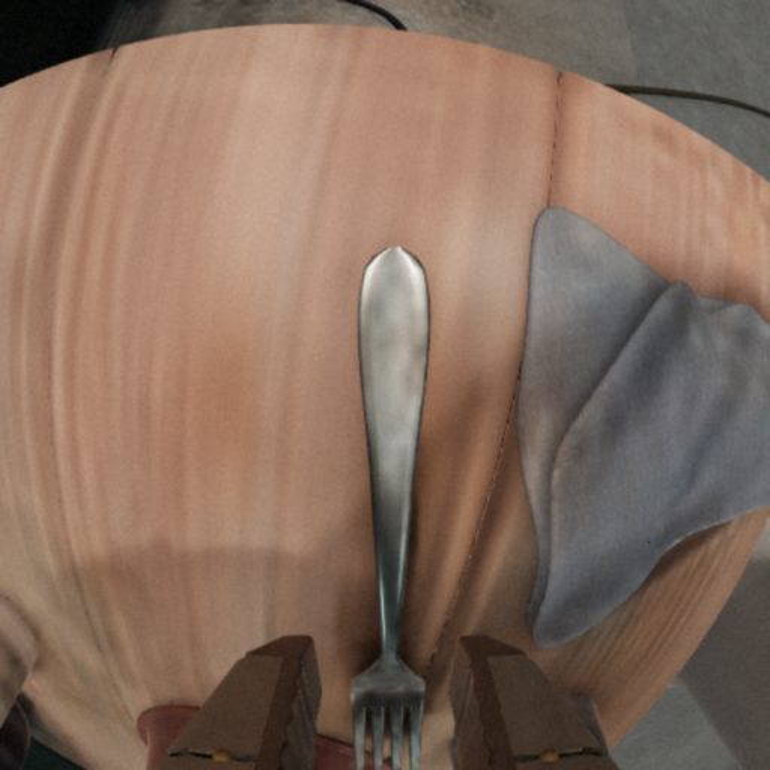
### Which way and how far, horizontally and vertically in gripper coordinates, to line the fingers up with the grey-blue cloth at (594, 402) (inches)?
right 2.1 inches, up 2.4 inches

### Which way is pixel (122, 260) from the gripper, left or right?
left

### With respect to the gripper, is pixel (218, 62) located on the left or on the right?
left

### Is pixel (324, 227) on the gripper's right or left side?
left

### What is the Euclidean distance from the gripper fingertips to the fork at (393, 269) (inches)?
about 3.8 inches

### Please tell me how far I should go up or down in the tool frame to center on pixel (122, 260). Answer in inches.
up 4.0 inches

